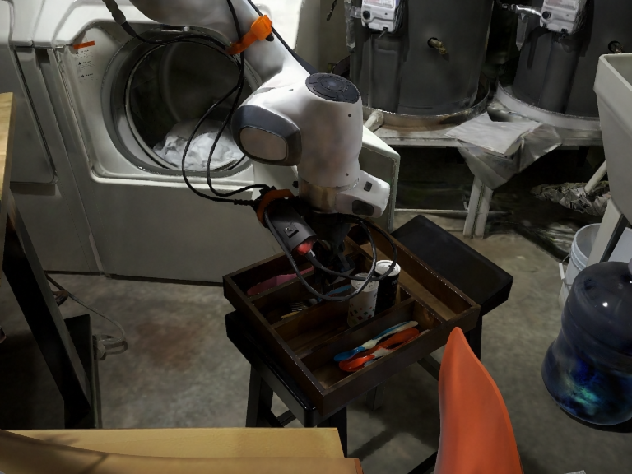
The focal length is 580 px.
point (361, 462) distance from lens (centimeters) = 149
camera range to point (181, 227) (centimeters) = 184
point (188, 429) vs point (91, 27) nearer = point (188, 429)
